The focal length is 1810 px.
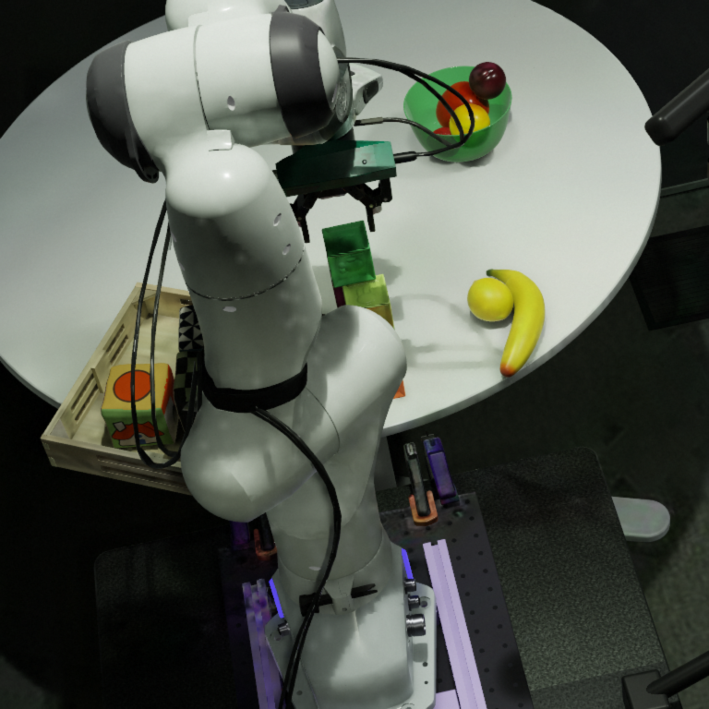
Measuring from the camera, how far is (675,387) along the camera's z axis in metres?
3.186

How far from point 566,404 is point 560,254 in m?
0.838

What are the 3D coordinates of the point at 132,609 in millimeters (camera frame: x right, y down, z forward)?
(-251, 289, 2054)

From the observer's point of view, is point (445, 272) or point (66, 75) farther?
point (66, 75)

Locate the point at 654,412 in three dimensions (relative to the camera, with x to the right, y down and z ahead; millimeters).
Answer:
(521, 100, 3153)

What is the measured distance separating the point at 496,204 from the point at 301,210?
1.355 feet

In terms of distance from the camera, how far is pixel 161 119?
60.02 inches

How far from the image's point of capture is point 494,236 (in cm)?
243.4

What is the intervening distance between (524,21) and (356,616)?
1.228 meters

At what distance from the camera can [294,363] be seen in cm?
160.5

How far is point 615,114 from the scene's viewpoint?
257.1 centimetres

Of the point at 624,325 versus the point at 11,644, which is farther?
the point at 624,325

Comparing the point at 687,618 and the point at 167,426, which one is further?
the point at 687,618

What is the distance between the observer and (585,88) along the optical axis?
2.622m

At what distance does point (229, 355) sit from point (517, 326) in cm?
73.4

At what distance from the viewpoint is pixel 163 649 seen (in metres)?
2.010

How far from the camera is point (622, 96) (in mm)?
2597
